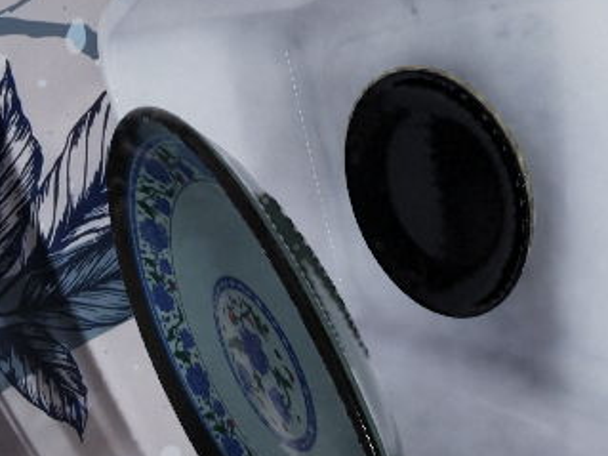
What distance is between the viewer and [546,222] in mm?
259

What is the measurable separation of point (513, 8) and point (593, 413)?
228 millimetres

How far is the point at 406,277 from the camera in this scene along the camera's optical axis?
1.133 ft

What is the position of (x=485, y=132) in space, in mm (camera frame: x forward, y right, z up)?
(259, 92, 52)

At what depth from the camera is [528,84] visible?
0.24 m

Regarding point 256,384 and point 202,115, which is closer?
point 256,384

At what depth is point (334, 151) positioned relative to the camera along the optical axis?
0.40m

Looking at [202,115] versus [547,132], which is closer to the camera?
[547,132]

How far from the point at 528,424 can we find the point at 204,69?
0.32 m

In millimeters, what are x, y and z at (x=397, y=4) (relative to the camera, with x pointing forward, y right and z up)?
(297, 51, 137)

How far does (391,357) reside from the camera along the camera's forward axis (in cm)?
37.6

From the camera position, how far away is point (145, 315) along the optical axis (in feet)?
0.63

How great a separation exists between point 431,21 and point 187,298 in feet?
0.68

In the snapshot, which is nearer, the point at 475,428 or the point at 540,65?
the point at 540,65

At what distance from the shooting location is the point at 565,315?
10.48 inches

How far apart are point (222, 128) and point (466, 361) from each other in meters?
0.24

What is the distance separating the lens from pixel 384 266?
356mm
